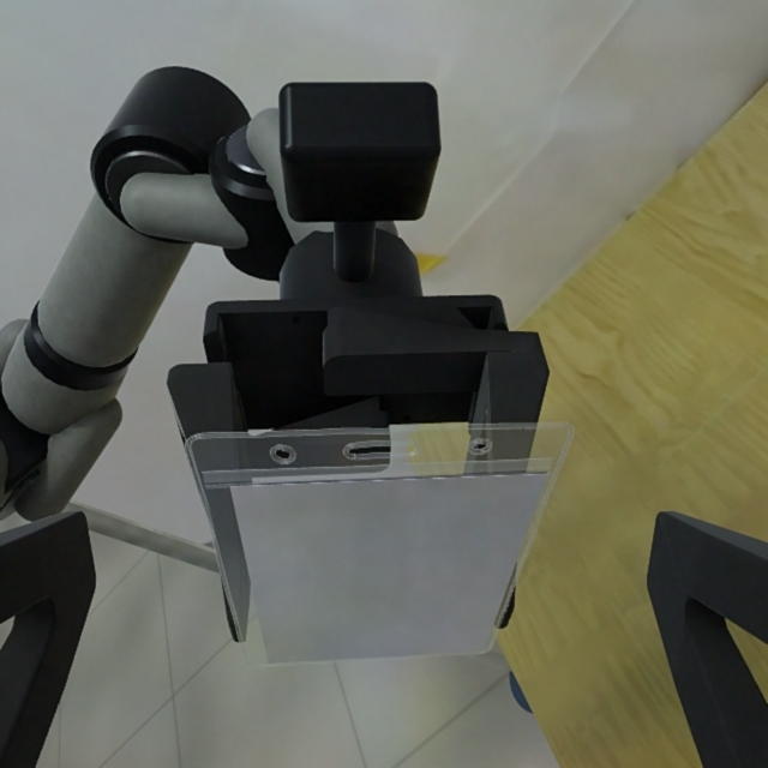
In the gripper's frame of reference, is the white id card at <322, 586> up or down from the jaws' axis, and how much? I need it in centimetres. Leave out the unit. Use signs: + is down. 5.1
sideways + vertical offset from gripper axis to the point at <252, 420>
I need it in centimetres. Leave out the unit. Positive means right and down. (-4.9, 5.4)
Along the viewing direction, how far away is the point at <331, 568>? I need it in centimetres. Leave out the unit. 18.6
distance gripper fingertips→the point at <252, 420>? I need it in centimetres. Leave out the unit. 18.0
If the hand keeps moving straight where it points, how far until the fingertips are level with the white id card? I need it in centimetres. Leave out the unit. 5.6
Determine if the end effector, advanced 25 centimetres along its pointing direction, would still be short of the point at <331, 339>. No
